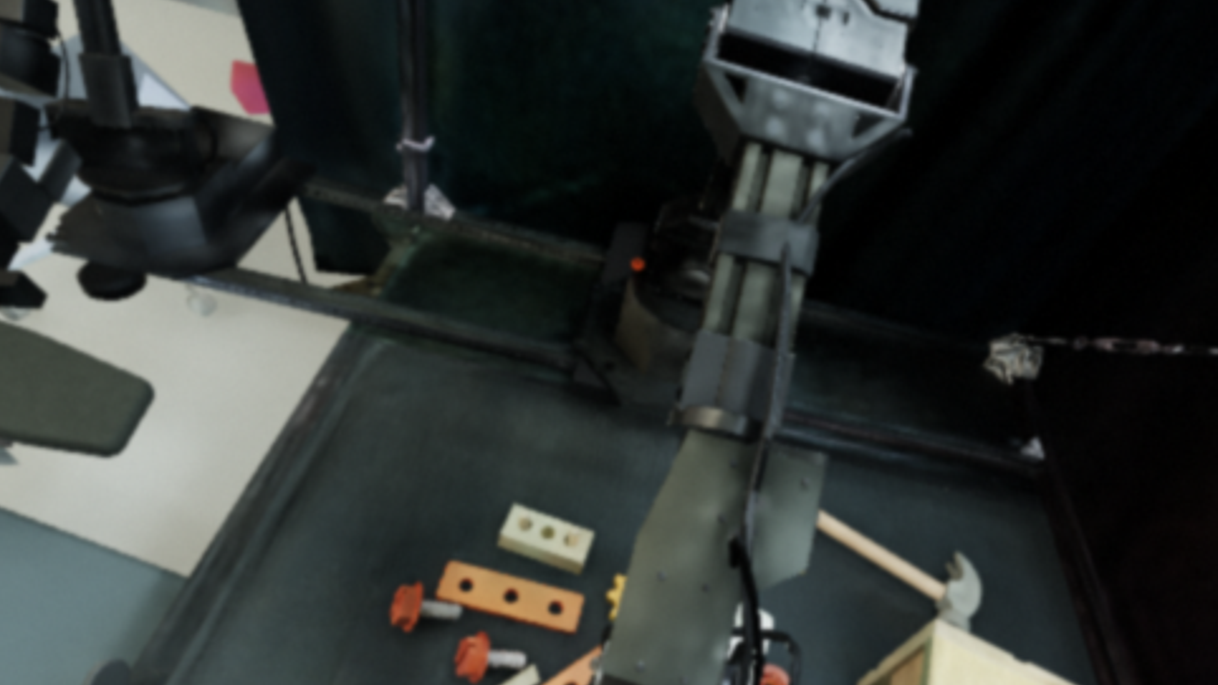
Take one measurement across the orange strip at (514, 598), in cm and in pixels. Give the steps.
Physical size: about 10.9 cm
Edge pixels: (442, 579), (578, 615)
Apparent size = sqrt((578 - 442)^2 + (615 - 579)^2) = 141 px
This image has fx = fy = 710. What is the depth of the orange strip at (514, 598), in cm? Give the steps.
Distance = focal length * physical size / apparent size = 710 * 10.9 / 141 = 54.9 cm
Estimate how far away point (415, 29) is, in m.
0.661
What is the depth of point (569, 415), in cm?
68.8
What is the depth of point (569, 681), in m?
0.519
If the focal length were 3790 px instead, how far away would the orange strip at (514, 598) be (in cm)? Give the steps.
Distance = focal length * physical size / apparent size = 3790 * 10.9 / 141 = 293.0 cm
